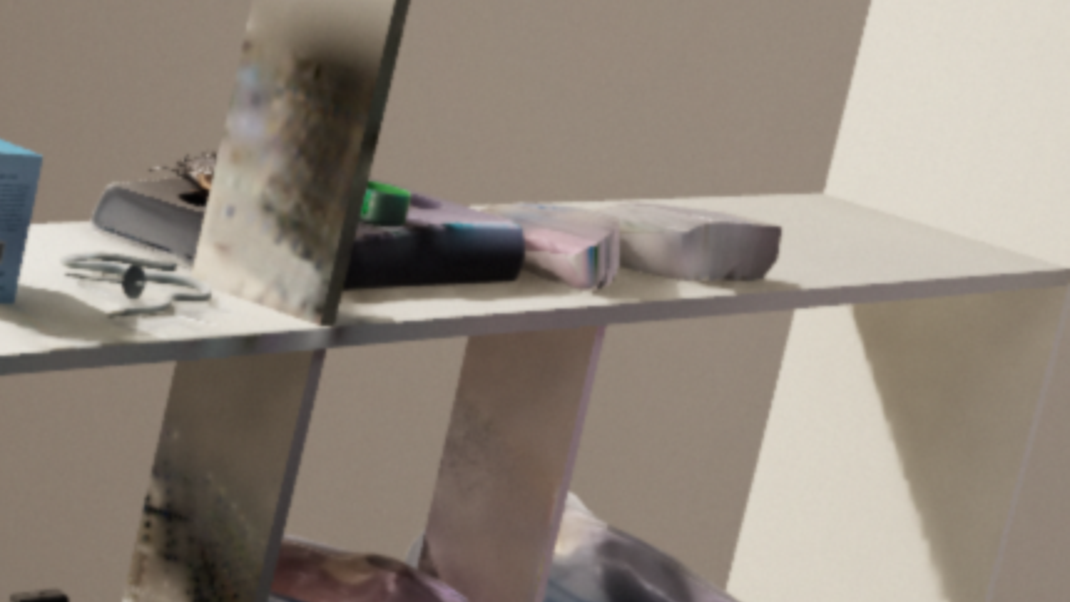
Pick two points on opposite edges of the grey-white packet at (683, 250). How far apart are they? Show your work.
True size ≈ 6.5 cm
Endpoints: (679, 280), (689, 209)
Apparent size = √((689 - 679)² + (280 - 209)²) = 72 px
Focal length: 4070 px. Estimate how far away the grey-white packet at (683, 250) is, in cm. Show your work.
Depth = focal length × true size / apparent size = 4070 × 6.5 / 72 = 367.4 cm
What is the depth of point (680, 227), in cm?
348.8
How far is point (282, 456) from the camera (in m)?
3.02
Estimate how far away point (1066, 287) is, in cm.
406.8
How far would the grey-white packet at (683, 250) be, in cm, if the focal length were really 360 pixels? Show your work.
Depth = focal length × true size / apparent size = 360 × 6.5 / 72 = 32.5 cm
